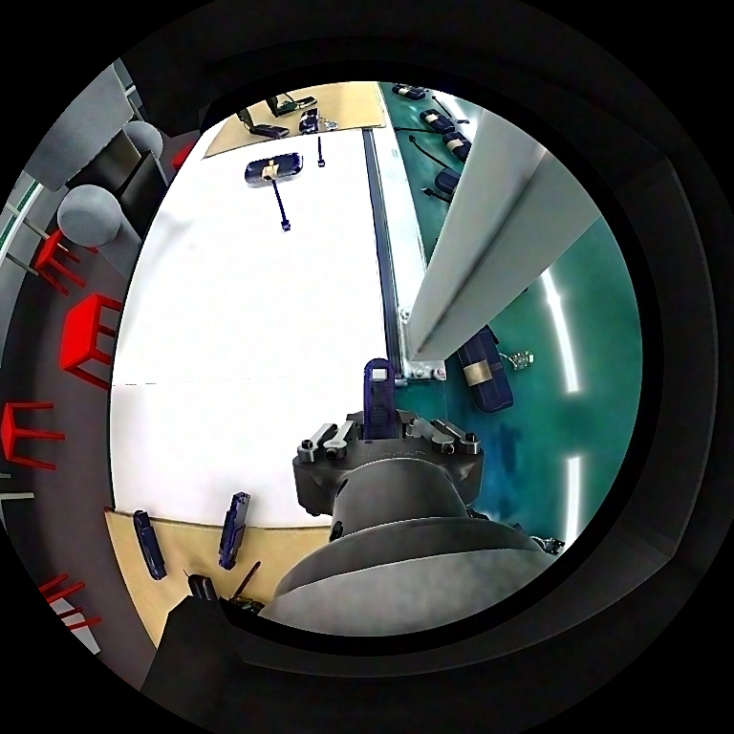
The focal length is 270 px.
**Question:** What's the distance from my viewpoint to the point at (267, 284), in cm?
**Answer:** 29.6cm

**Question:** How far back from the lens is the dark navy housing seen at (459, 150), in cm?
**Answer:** 37.2cm

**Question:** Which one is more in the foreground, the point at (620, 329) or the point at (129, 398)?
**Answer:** the point at (129, 398)

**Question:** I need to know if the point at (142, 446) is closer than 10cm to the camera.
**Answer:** nope

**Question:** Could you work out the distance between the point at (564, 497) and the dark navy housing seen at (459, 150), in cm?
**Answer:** 58.4cm

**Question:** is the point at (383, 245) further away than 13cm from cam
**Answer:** yep

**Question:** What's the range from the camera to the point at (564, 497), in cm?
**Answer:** 26.2cm

